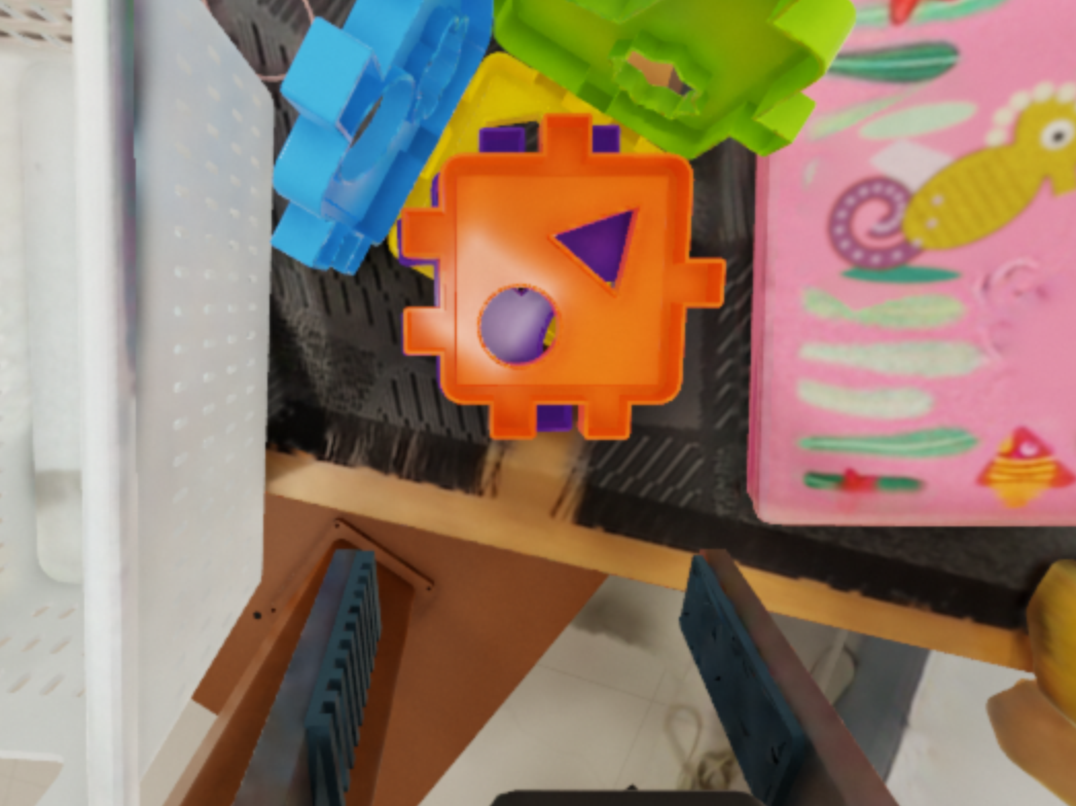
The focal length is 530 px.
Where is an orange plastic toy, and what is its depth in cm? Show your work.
Pixel: (509, 212)
Edges: (563, 113), (563, 405)
Span in pixels = 405 − 113 = 292 px
Real span ≈ 11.2 cm
Distance from the camera = focal length × real span ÷ span in pixels = 530 × 11.2 ÷ 292 = 20.3 cm
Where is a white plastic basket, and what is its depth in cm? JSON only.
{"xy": [91, 116], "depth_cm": 11.3}
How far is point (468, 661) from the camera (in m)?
0.777
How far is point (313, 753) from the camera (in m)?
0.083
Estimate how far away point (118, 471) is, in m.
0.125
